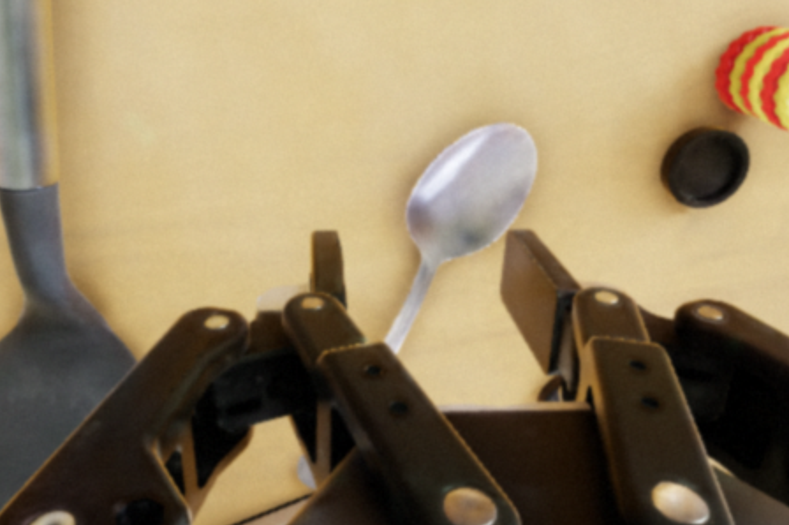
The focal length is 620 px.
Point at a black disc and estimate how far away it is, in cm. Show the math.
Pixel: (685, 164)
Endpoints: (673, 198), (737, 134)
Size in pixels = √((737 - 673)² + (198 - 134)²) = 91 px
True size ≈ 3.3 cm
Depth = focal length · true size / size in pixels = 620 · 3.3 / 91 = 22.5 cm
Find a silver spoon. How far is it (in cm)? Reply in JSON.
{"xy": [474, 175], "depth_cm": 23.4}
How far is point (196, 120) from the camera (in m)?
0.23
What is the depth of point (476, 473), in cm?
7.6
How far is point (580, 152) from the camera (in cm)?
24.0
